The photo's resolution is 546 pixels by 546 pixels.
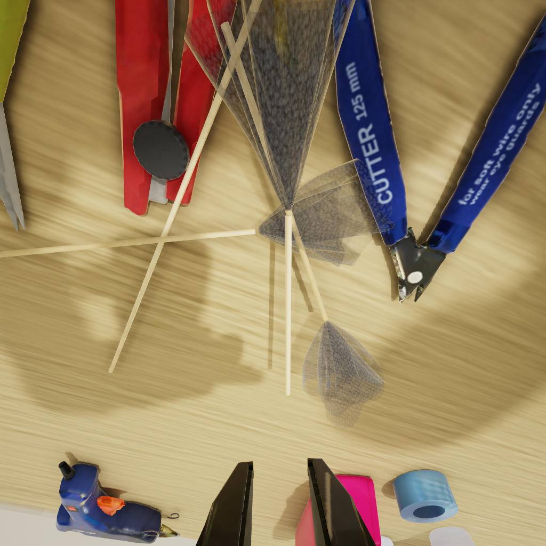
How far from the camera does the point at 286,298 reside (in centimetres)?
14.1

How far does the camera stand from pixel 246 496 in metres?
0.07

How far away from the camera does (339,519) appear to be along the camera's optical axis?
0.06 m

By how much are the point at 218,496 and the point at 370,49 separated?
147 millimetres

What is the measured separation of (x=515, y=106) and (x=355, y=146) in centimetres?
6.0

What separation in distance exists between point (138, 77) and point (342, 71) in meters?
0.08

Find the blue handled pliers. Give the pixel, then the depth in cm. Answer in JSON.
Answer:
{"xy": [530, 94], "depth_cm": 10.3}

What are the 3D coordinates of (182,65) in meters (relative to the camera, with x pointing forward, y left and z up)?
(0.100, 0.033, 0.075)

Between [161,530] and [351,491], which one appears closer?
[351,491]

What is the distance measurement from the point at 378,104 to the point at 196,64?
0.07 meters

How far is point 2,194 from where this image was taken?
13.6 cm

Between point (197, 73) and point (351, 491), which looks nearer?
point (197, 73)

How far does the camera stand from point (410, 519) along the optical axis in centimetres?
28.3

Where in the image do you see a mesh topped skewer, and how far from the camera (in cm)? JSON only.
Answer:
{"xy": [238, 50], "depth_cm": 7.9}

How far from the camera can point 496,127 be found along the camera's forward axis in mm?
111

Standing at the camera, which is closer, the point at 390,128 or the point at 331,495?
the point at 331,495

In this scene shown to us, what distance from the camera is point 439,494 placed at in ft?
0.86

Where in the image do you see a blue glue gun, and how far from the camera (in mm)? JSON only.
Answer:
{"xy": [85, 504], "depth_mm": 285}

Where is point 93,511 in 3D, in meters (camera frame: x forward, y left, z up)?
(0.301, 0.195, -0.259)

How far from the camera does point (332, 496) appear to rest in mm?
69
